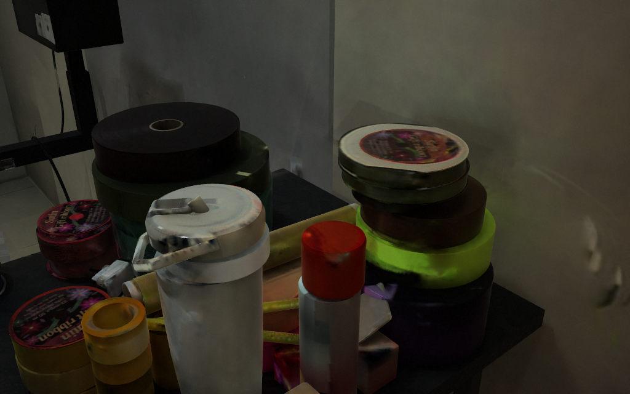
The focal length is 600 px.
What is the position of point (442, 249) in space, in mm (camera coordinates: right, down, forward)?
(131, 54, 616)

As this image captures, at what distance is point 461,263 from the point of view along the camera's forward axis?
61.9 centimetres

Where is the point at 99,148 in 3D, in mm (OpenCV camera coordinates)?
(-258, -58, 719)

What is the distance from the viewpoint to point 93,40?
1141mm

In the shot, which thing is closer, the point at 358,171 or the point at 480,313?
the point at 358,171

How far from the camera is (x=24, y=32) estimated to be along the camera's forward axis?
4.217 ft

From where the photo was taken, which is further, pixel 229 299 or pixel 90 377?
pixel 90 377

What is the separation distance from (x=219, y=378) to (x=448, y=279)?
0.257 meters

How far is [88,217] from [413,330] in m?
0.456

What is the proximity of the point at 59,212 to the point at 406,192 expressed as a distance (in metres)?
0.496

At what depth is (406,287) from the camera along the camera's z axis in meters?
0.632

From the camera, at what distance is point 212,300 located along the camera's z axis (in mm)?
467

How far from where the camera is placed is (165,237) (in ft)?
1.463

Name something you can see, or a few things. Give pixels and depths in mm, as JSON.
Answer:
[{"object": "yellow roll", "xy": [109, 345], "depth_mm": 502}, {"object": "neon ribbon roll", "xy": [442, 266], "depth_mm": 616}]

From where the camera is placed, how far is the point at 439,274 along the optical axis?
0.620m

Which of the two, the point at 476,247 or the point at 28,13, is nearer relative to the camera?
the point at 476,247

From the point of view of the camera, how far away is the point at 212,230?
1.458 feet

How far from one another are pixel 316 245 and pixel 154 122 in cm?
37.4
